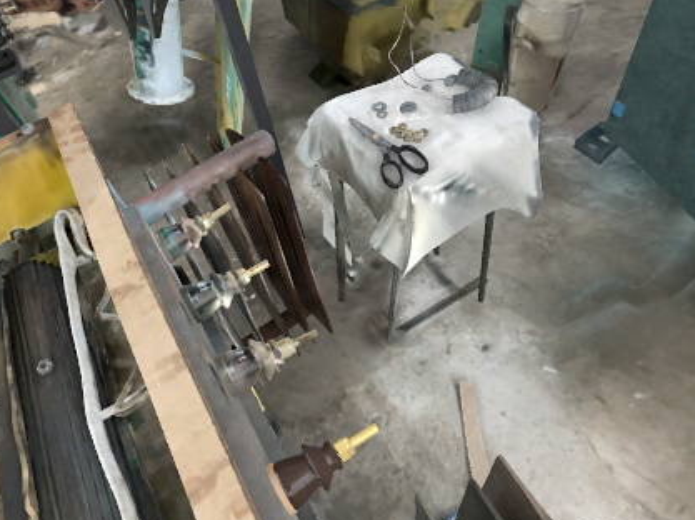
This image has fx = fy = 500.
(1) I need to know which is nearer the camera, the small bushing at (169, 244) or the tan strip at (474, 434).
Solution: The small bushing
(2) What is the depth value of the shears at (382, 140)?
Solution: 98.0 centimeters
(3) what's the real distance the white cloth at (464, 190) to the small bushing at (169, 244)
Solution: 59.4 centimeters
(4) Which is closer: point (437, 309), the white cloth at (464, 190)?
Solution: The white cloth at (464, 190)
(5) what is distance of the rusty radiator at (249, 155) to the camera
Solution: 88.9 centimeters
